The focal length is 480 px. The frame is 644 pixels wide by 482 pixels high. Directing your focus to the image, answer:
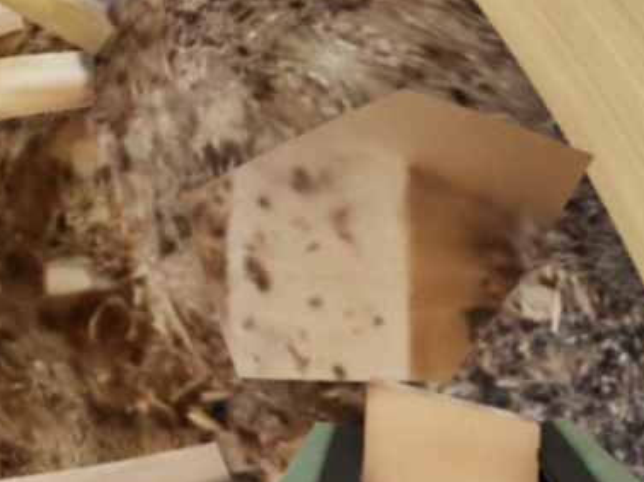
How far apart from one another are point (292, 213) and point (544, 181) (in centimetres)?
15.0

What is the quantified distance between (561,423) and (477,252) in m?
0.17

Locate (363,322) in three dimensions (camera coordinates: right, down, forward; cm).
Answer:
(2.2, 4.5, 25.8)

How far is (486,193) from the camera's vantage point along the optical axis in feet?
0.86

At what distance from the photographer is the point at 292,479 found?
80 mm

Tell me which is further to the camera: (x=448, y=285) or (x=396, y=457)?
(x=448, y=285)

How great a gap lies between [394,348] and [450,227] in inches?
2.93

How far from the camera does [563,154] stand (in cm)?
26.0

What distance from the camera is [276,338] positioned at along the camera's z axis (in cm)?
26.3

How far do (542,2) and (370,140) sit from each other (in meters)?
0.14

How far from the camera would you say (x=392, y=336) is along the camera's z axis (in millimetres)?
254

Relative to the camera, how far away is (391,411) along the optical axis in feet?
0.30

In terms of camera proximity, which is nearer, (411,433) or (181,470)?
(411,433)

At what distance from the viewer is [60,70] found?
34.3 centimetres

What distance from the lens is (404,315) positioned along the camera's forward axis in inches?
10.04

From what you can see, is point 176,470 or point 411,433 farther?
point 176,470

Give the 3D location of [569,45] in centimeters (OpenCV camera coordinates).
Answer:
(14.7, -12.2, 24.7)
